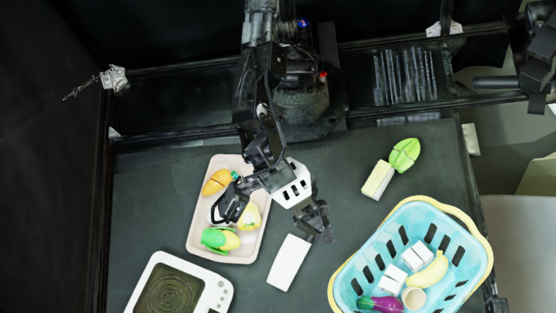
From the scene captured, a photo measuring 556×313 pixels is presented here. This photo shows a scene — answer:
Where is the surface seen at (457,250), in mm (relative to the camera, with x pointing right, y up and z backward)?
(337, -176, -1228)

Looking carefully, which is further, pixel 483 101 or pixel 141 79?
pixel 141 79

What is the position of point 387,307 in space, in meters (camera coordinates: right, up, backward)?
(0.195, -0.268, -1.167)

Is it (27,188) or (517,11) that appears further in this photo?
(517,11)

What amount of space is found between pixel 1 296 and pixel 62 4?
0.566m

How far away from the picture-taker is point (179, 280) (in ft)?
4.125

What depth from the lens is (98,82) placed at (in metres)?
1.460

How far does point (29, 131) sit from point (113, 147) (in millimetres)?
319

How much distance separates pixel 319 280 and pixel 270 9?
546 millimetres

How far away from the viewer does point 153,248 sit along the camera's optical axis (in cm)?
133.0

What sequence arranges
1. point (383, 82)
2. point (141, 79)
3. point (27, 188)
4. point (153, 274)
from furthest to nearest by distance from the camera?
point (141, 79) > point (383, 82) > point (153, 274) > point (27, 188)

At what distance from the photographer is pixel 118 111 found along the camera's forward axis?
1.480 meters

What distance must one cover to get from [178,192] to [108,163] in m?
0.170

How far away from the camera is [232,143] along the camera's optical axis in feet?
4.586

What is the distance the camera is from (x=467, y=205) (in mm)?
1261

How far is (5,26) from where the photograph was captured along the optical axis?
1.089 meters

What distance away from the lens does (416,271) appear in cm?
121.6
